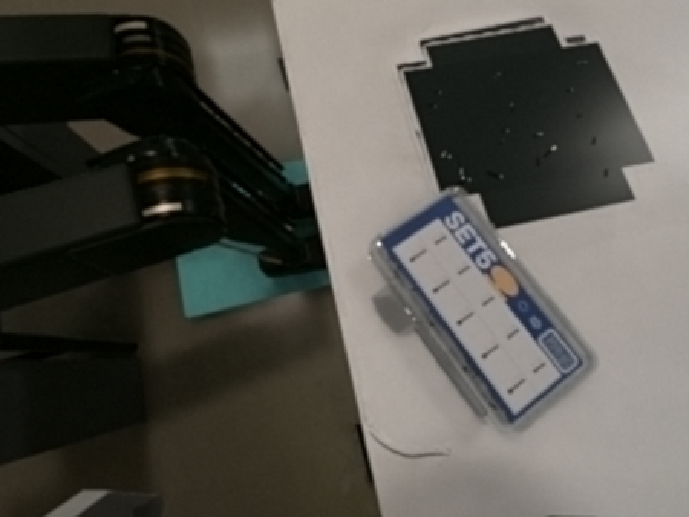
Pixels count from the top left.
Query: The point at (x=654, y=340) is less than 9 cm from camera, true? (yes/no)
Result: no
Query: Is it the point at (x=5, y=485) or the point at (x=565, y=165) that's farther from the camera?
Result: the point at (x=5, y=485)
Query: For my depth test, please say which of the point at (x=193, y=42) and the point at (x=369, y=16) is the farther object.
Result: The point at (x=193, y=42) is further.
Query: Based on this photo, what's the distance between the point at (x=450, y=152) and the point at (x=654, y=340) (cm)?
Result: ~17.1 cm
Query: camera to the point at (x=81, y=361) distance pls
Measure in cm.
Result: Approximately 73.4 cm.
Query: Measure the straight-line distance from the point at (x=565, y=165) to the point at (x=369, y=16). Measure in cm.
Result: ~18.0 cm
